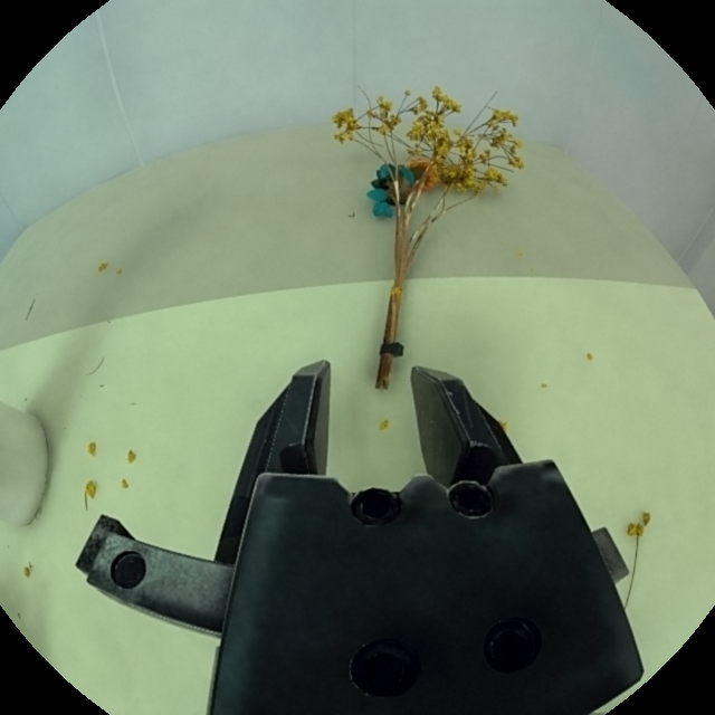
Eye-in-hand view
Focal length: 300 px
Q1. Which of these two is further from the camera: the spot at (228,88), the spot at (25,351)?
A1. spot at (228,88)

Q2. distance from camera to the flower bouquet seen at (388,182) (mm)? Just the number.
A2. 201

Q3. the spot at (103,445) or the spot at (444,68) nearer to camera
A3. spot at (103,445)

